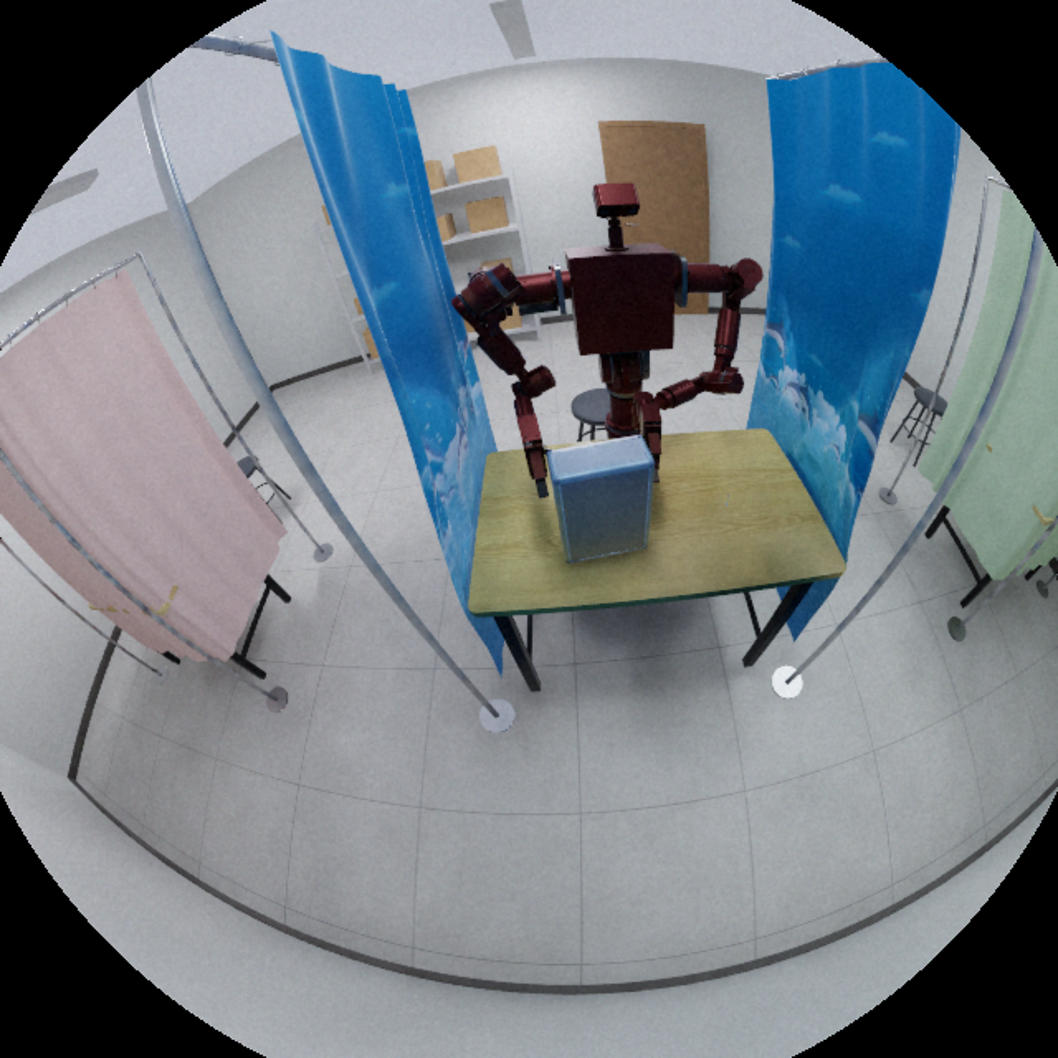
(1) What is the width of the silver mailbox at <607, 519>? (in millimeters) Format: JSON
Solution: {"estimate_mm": 210}
